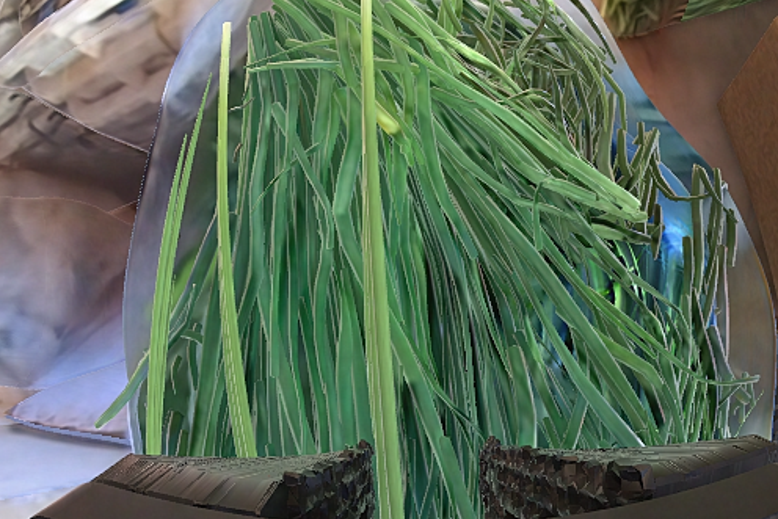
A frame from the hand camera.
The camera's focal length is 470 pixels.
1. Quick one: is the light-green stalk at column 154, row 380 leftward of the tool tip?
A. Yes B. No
A
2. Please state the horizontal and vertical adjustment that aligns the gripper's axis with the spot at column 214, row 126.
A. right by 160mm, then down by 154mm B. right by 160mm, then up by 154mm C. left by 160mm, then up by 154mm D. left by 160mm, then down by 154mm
C
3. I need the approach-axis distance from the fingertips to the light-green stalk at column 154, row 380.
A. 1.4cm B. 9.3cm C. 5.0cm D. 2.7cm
B
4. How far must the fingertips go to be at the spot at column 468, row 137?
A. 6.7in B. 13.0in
A
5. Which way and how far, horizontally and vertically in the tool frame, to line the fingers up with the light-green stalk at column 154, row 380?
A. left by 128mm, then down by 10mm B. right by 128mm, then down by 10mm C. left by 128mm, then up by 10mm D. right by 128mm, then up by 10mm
A
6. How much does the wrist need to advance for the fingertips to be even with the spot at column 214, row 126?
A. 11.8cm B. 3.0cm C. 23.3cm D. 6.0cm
C
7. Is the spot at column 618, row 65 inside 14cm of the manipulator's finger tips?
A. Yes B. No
B
